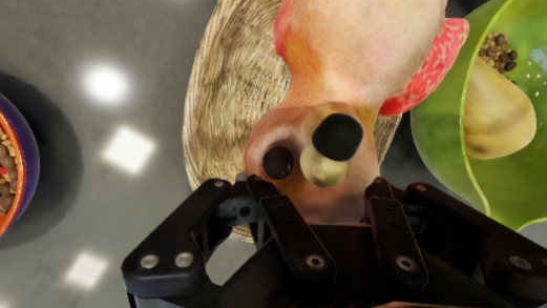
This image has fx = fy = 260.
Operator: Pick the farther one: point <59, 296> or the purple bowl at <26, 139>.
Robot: Point <59, 296>
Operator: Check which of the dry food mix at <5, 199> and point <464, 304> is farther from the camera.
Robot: The dry food mix at <5, 199>
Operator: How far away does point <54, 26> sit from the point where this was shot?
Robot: 18.8 centimetres
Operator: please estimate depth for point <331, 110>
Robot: 10.2 centimetres
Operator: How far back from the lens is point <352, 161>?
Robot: 11.4 centimetres
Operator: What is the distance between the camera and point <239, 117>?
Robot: 23.0 centimetres
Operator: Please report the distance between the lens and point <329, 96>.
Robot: 12.8 centimetres
